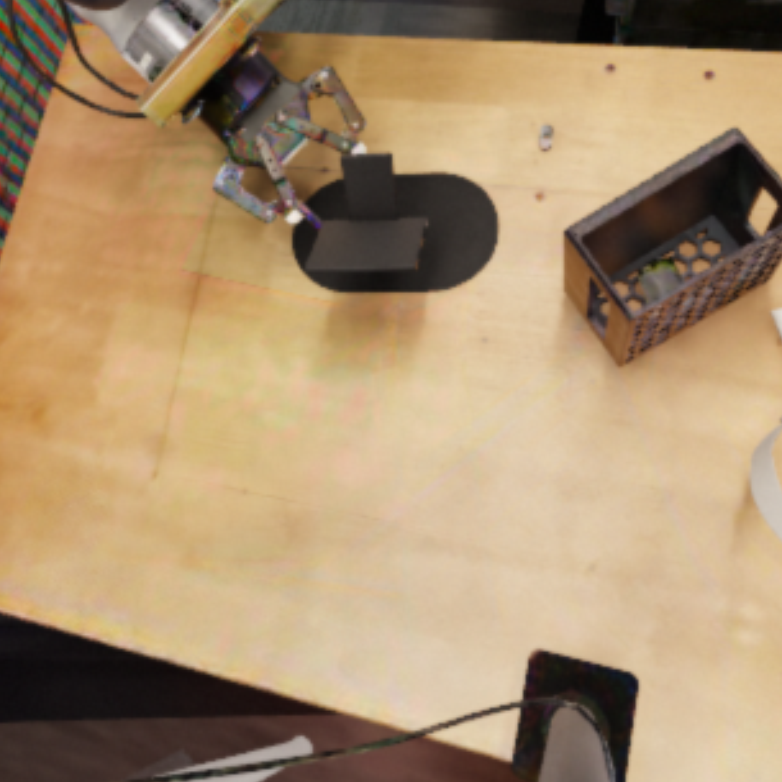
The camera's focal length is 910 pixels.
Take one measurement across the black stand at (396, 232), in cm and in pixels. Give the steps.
True span: about 11.0 cm
Opposite edges: (396, 174), (396, 292)
Span in pixels = 292 - 174 = 118 px
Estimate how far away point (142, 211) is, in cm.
89.2
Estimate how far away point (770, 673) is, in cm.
64.1
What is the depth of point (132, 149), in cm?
91.5
